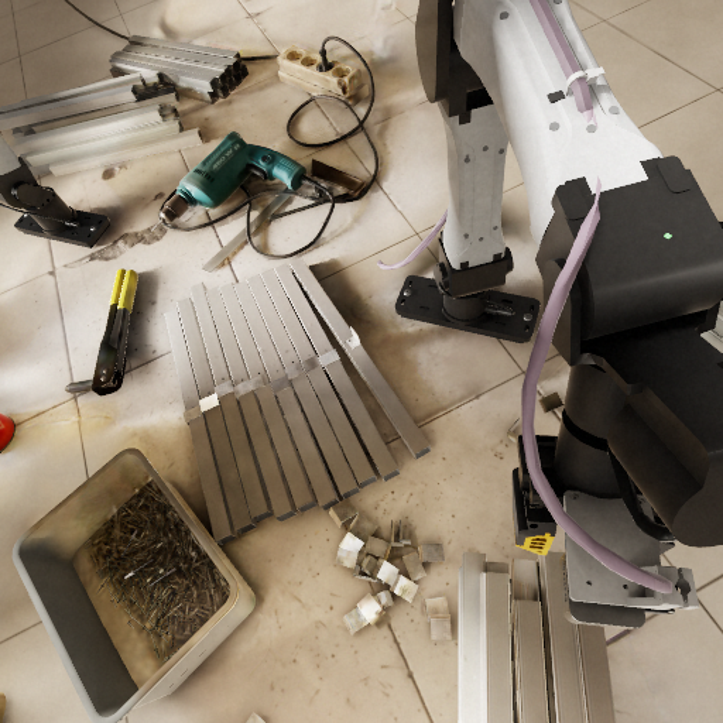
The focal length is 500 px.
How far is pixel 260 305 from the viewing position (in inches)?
30.57

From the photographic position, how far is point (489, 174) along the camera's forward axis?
472 mm

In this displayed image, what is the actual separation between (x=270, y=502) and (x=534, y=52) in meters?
0.530

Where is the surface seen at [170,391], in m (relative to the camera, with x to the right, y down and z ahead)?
(-0.290, 0.046, 0.752)

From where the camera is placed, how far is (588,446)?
12.25 inches

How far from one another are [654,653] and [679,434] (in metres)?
0.412

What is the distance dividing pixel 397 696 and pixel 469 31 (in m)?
0.597

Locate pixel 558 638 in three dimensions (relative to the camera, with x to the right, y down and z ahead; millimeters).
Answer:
(169, 238, 426)

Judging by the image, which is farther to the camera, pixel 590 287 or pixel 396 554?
pixel 396 554

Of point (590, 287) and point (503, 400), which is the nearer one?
point (590, 287)

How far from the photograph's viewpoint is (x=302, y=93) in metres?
1.081

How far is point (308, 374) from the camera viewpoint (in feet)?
2.298

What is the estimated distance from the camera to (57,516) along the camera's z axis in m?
0.573

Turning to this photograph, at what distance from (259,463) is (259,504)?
5.3 centimetres

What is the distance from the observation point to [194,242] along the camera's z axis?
906 millimetres

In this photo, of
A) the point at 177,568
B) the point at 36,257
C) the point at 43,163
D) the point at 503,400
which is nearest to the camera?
the point at 177,568

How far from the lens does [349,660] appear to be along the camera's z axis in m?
0.541
